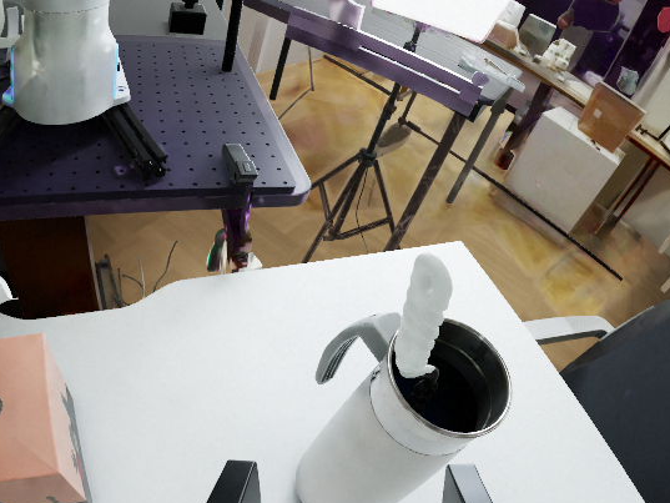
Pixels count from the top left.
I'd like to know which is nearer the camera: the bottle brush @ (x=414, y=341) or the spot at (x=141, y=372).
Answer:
the bottle brush @ (x=414, y=341)
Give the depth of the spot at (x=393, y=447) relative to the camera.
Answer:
approx. 0.250m
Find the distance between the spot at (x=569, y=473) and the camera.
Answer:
approx. 0.465m
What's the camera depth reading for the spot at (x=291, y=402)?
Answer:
approx. 0.454m
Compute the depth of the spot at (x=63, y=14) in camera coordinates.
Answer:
approx. 0.385m
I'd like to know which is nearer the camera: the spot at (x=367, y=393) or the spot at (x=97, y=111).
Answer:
the spot at (x=367, y=393)
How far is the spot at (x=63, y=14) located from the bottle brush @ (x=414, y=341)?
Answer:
approx. 0.493m
